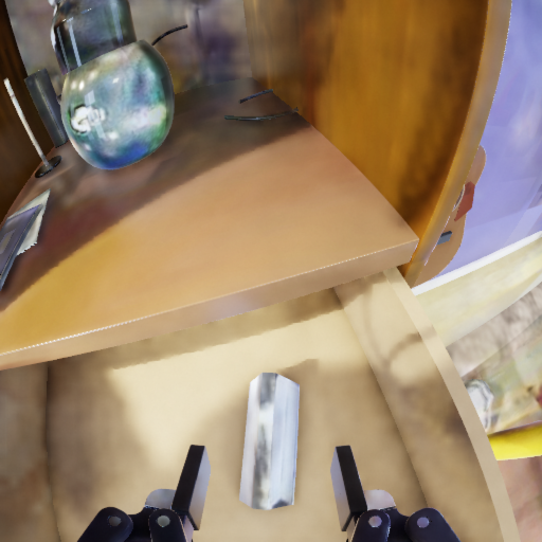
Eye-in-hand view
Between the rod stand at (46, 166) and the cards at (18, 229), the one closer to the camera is the cards.
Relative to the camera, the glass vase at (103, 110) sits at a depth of 133 mm.
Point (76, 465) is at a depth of 148 mm.
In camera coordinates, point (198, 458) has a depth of 94 mm.
